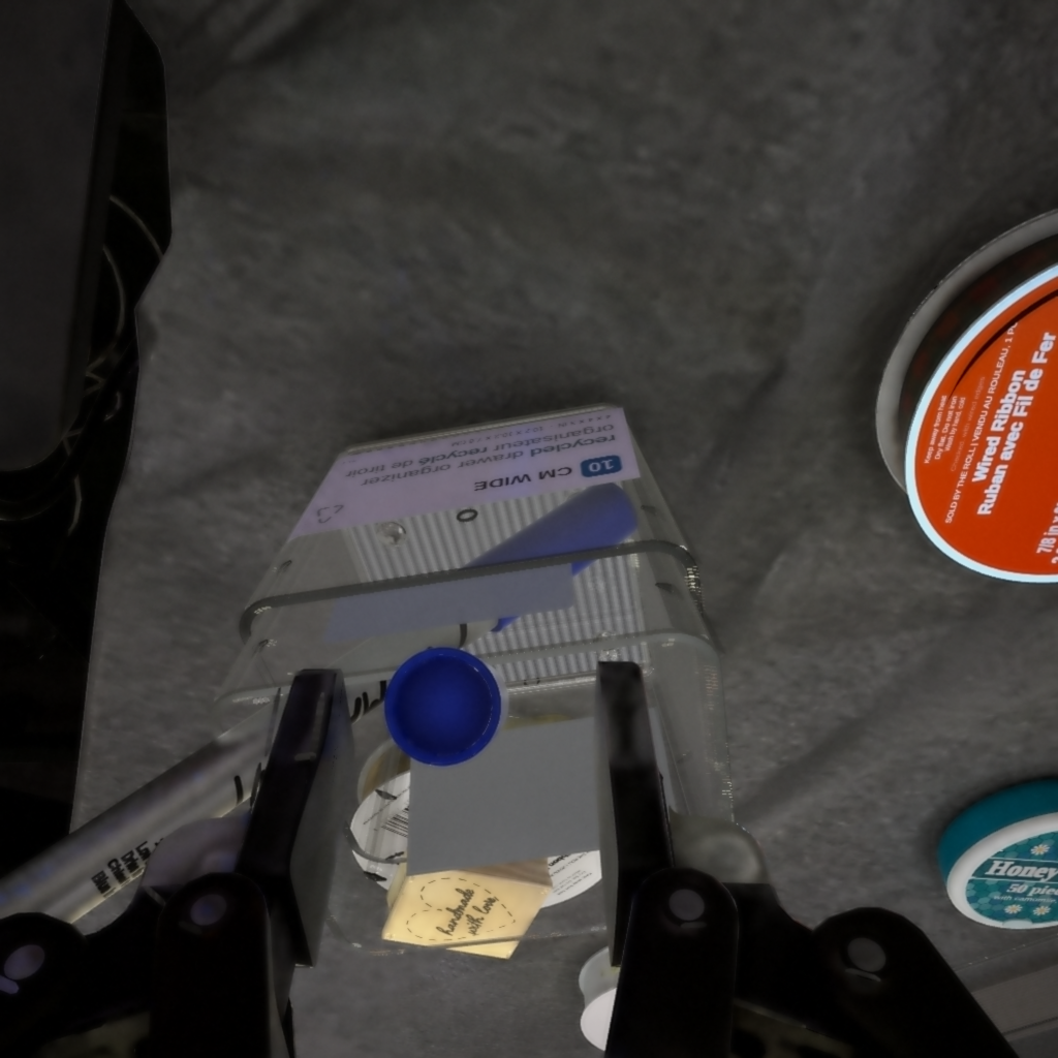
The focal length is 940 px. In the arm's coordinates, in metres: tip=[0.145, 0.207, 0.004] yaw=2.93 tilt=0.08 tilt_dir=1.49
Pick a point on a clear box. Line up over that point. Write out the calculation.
Clear box: pixel (492, 480)
Where the gripper would land: (475, 664)
Gap right in the picture ~ 0.001 m
Gap up in the picture ~ -0.014 m (measured in the arm's xy plane; from this camera angle, the point appears above the landing spot)
Picture right, in the arm's axes = (cos(yaw), sin(yaw)) = (cos(2.93), sin(2.93)) = (-0.978, 0.210)
Picture up, in the arm's axes = (-sin(yaw), cos(yaw)) = (-0.210, -0.978)
Move = gap right * picture right + gap up * picture up = 0.001 * (-0.978, 0.210) + (-0.014) * (-0.210, -0.978) = (0.002, 0.014) m
Target = tip + move = (0.145, 0.207) + (0.002, 0.014) = (0.147, 0.221) m
Length of the move = sqrt(0.002**2 + 0.014**2) = 0.014 m
Lined up already (within 0.02 m)? 0.014 < 0.02, so yes
